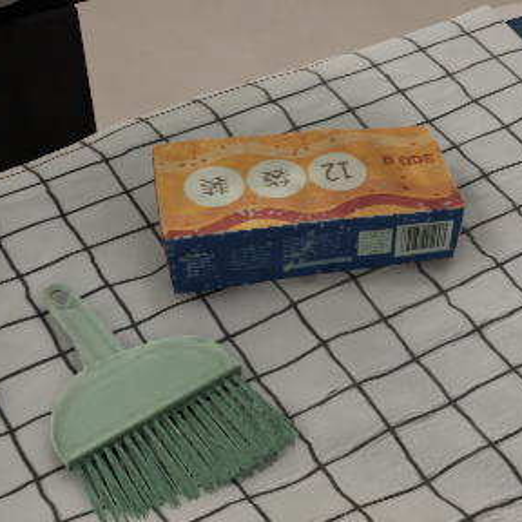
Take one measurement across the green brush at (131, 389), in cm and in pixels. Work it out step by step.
Physical size ~ 11.3 cm
Opposite edges: (52, 439), (211, 340)
Size in pixels = sqrt((211 - 52)**2 + (439 - 340)**2) = 187 px
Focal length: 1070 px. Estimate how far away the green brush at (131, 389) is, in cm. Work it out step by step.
Depth = focal length * physical size / size in pixels = 1070 * 11.3 / 187 = 64.7 cm
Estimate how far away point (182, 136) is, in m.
0.823
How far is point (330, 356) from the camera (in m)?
0.683
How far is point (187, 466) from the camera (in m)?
0.620
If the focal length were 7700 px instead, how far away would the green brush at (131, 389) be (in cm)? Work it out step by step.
Depth = focal length * physical size / size in pixels = 7700 * 11.3 / 187 = 465.3 cm
